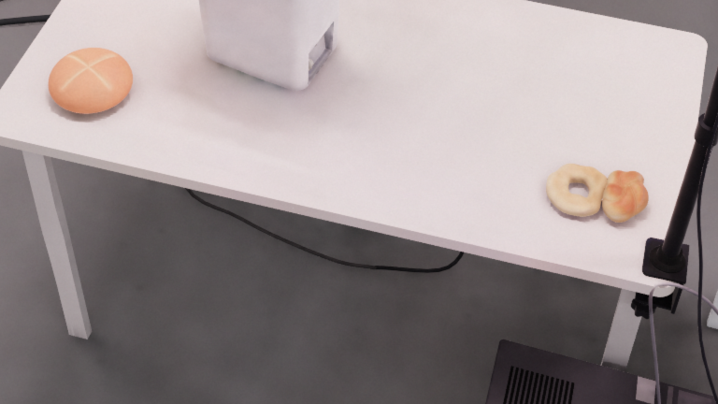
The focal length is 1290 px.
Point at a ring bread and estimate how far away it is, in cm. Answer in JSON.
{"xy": [577, 201], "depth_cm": 213.7}
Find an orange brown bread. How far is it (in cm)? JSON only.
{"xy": [616, 205], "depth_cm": 212.0}
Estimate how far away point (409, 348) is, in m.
2.81
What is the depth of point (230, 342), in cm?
281.6
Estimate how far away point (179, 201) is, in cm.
309.4
